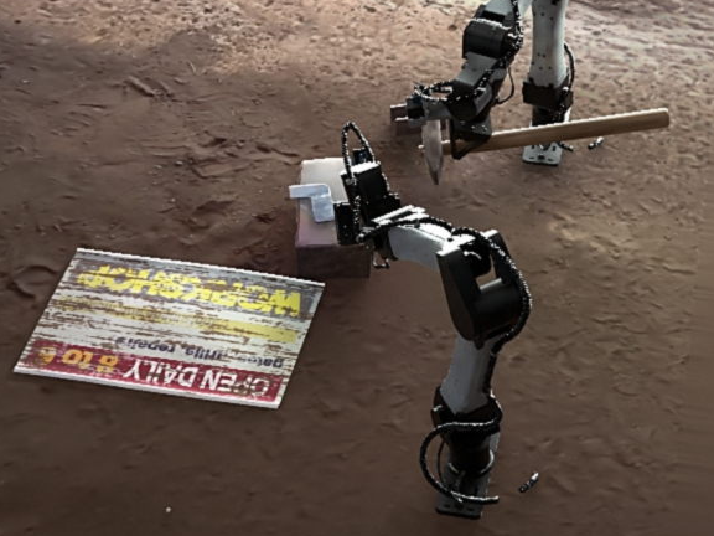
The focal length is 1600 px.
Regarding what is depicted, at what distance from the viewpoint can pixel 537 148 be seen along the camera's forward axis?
3017 millimetres

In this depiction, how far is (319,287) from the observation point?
2735 millimetres

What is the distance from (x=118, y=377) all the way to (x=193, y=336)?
145mm

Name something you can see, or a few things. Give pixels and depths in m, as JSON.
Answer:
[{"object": "wooden handled hammer", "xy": [570, 132], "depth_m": 2.756}, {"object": "printed sign", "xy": [99, 340], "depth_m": 2.670}]

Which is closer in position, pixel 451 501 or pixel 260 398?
pixel 451 501

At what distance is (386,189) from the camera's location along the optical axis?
2379mm

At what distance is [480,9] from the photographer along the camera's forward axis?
103.34 inches

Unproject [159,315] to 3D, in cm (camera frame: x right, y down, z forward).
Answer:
(-33.4, 8.1, 270.4)

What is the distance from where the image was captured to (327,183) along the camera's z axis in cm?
282.9

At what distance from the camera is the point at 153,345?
2.653 meters

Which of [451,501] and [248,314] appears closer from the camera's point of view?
[451,501]

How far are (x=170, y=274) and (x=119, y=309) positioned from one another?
0.114 metres

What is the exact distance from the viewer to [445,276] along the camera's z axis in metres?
2.141

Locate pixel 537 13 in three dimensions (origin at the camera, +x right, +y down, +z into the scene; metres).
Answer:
(0.320, -0.451, 2.828)

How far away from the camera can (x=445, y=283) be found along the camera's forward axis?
2.150 metres

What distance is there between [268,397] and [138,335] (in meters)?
0.271

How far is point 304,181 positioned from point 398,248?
57.0 cm

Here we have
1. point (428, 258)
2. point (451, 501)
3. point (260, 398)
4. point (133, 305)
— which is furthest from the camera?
point (133, 305)
